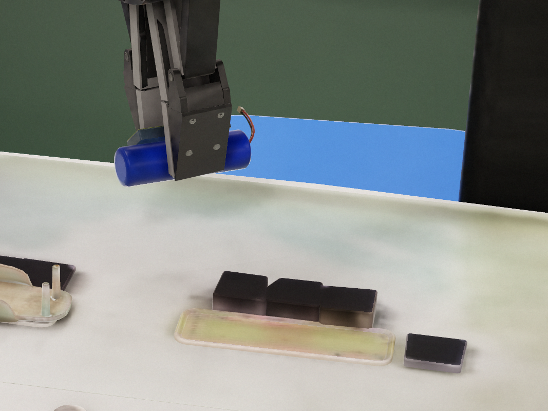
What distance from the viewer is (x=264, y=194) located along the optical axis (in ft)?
3.415

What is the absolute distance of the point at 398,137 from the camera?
1.732 metres

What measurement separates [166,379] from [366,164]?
32.50 inches

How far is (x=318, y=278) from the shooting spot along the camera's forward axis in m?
0.963

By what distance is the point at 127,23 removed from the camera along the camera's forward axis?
3.197 feet

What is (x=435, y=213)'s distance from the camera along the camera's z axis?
40.56 inches

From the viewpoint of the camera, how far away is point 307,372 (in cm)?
88.5

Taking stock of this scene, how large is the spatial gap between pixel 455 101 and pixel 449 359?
6.675 ft

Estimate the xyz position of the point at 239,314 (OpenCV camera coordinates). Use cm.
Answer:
(-1.6, 5.1, 92.4)

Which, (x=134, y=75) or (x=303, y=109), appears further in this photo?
(x=303, y=109)

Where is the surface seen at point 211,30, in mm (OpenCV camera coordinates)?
(-29, -81, 914)

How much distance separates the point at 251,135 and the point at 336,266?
80 mm

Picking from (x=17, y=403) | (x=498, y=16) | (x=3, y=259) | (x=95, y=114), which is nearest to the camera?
(x=17, y=403)

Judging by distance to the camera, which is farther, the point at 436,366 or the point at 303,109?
the point at 303,109

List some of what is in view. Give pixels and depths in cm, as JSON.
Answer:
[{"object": "black block", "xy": [295, 297], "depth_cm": 92.4}]

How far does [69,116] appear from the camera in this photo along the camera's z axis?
2.793 metres

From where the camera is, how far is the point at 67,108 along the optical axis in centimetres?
281.6

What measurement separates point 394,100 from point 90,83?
0.446m
